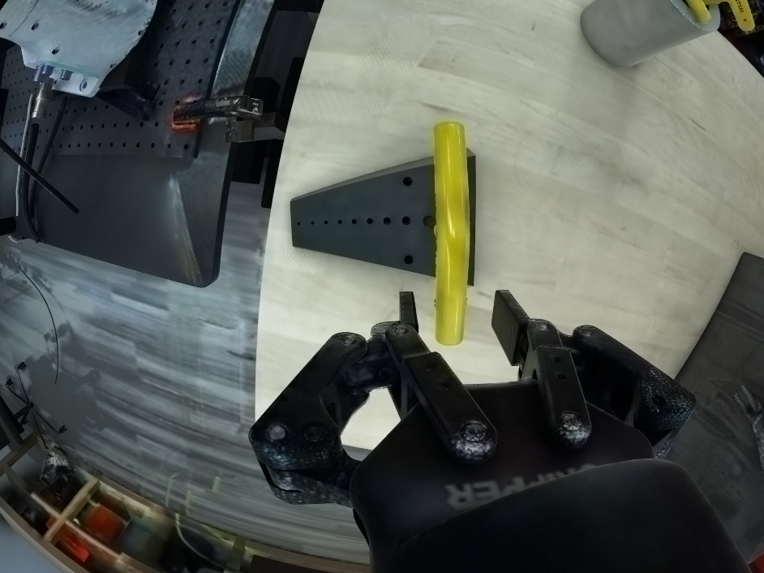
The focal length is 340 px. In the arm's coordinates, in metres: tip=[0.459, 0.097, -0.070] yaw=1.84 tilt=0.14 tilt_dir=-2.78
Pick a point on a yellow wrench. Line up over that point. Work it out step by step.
Yellow wrench: at (452, 152)
Going straight down, the gripper lands at: (448, 298)
Gap right in the picture: about 0.001 m
Gap up in the picture: about 0.080 m
Picture right, in the arm's axes = (cos(yaw), sin(yaw)) = (cos(1.84), sin(1.84)) = (-0.266, 0.964)
Picture up, in the arm's axes = (-sin(yaw), cos(yaw)) = (-0.964, -0.266)
Move = gap right * picture right + gap up * picture up = 0.001 * (-0.266, 0.964) + 0.080 * (-0.964, -0.266) = (-0.077, -0.020) m
New position = tip + move = (0.459, 0.097) + (-0.077, -0.020) = (0.382, 0.077) m
Distance to move = sqrt((-0.077)^2 + (-0.020)^2) = 0.080 m
Lined up before the move (within 0.02 m)? 0.080 >= 0.02, so no
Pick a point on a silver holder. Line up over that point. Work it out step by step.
Silver holder: at (640, 15)
Going straight down, the gripper lands at: (448, 298)
Gap right in the picture: about 0.217 m
Gap up in the picture: about 0.268 m
Picture right, in the arm's axes = (cos(yaw), sin(yaw)) = (cos(1.84), sin(1.84)) = (-0.266, 0.964)
Picture up, in the arm's axes = (-sin(yaw), cos(yaw)) = (-0.964, -0.266)
Move = gap right * picture right + gap up * picture up = 0.217 * (-0.266, 0.964) + 0.268 * (-0.964, -0.266) = (-0.316, 0.138) m
New position = tip + move = (0.459, 0.097) + (-0.316, 0.138) = (0.143, 0.235) m
Distance to move = sqrt((-0.316)^2 + 0.138^2) = 0.345 m
Lined up before the move (within 0.02 m)? 0.345 >= 0.02, so no
